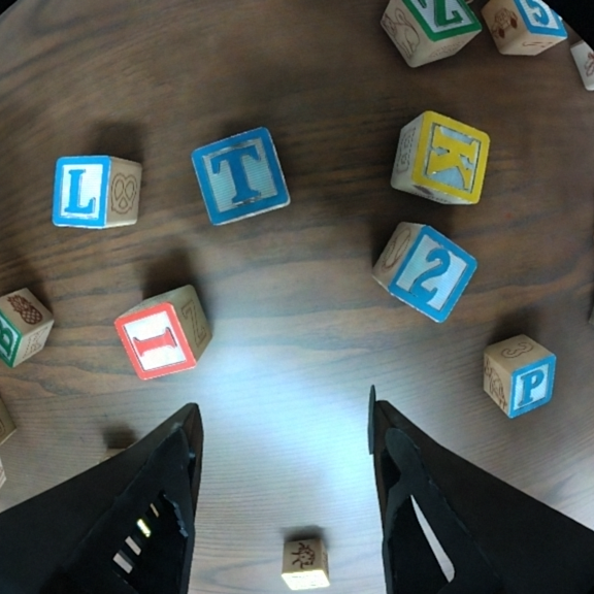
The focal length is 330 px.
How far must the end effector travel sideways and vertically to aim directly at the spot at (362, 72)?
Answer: Just 3 centimetres to the right and 12 centimetres up.
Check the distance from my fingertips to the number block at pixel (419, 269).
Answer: I estimate 7 centimetres.
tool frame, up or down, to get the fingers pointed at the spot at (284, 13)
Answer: In the gripper frame, the vertical direction toward the spot at (284, 13) is up.
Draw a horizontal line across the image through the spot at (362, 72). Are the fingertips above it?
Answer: No.
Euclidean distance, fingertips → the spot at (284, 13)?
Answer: Estimated at 18 centimetres.
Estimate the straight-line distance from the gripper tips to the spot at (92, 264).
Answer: Distance is 13 centimetres.
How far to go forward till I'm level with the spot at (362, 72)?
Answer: Approximately 8 centimetres.
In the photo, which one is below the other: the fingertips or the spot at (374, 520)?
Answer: In the photo, the spot at (374, 520) is below the fingertips.
